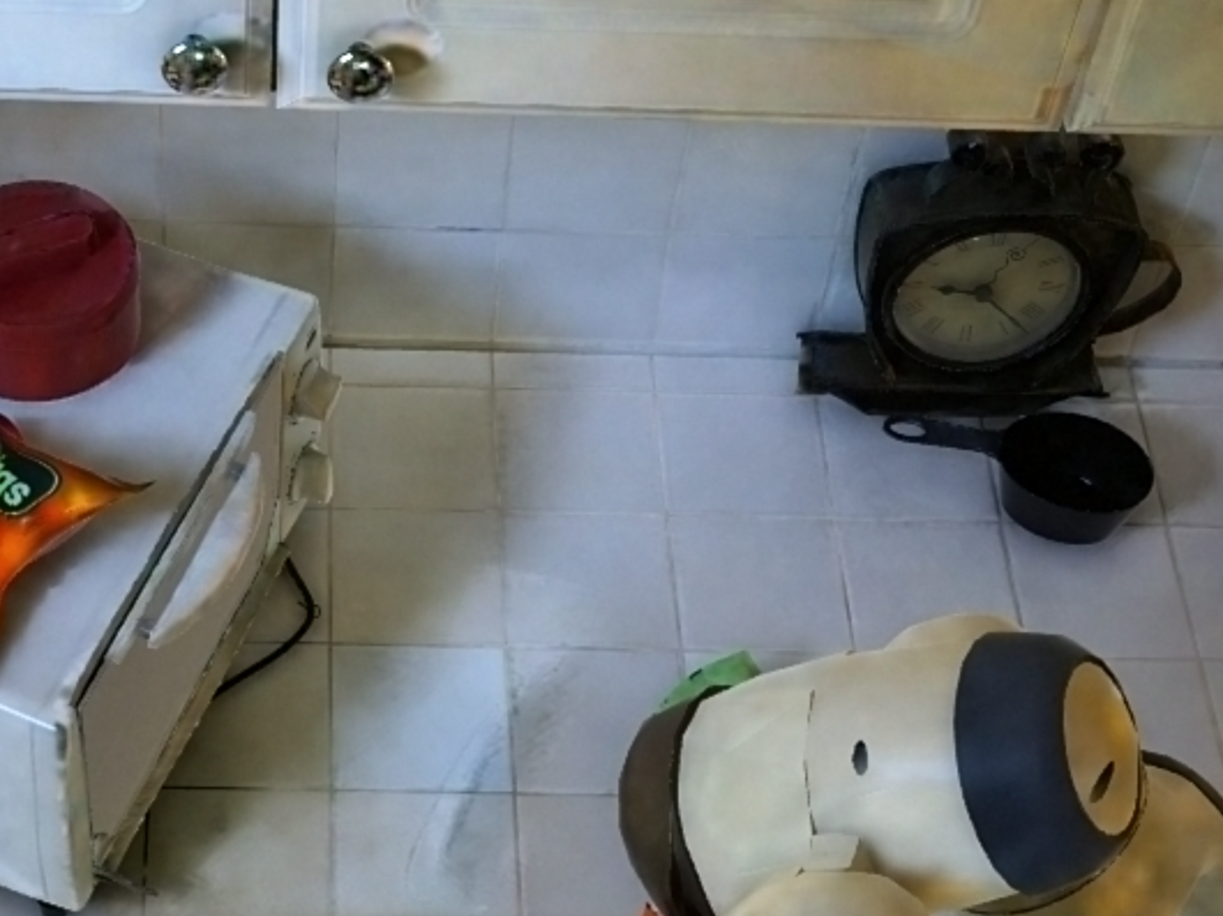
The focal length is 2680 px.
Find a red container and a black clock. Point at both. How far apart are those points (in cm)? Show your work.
Red container: pixel (77, 271), depth ≈ 151.9 cm
Black clock: pixel (995, 264), depth ≈ 172.0 cm
Gap in the image plane ≈ 56.8 cm
Depth gap = 172.0 - 151.9 = 20.1 cm
Total distance = √(gap in the image plane² + depth gap²) = √(56.8² + 20.1²) = 60.3 cm
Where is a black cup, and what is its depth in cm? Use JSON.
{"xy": [1076, 458], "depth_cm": 180.0}
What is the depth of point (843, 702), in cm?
105.9
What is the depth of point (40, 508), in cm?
141.4
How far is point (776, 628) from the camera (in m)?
1.72
